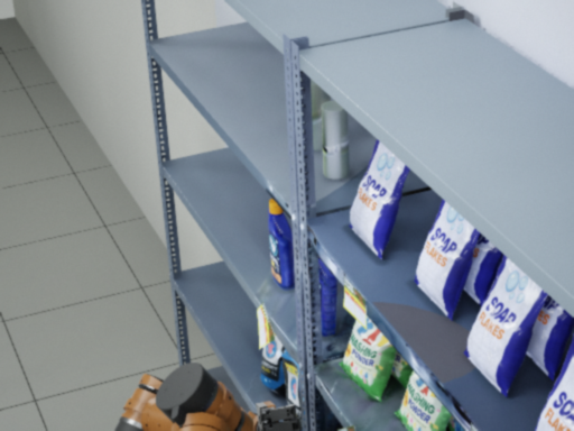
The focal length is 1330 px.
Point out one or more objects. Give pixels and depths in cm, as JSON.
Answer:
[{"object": "white blue bag", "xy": [383, 190], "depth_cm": 265.9}, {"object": "price tag", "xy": [352, 299], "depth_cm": 262.0}]

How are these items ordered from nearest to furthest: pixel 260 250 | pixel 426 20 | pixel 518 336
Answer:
pixel 518 336 → pixel 426 20 → pixel 260 250

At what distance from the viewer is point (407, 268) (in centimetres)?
265.1

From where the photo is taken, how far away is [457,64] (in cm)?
255.7

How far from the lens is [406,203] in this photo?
288.6 centimetres

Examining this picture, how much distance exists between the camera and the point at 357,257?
8.849 feet

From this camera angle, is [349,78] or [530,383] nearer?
[530,383]

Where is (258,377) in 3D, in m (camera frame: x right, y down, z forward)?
(-0.079, 0.447, 3.658)

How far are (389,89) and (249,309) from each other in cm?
161.0

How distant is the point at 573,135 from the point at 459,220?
29.7 centimetres

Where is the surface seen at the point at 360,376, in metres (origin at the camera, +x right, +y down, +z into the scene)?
(0.161, 0.354, 2.915)

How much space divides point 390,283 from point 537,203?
594 mm

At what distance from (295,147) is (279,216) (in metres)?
0.507

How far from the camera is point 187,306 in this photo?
402.0cm

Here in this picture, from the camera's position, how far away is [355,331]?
2.948m

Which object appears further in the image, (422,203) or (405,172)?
(422,203)

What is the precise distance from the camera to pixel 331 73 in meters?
2.544

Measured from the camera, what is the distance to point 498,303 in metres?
2.280
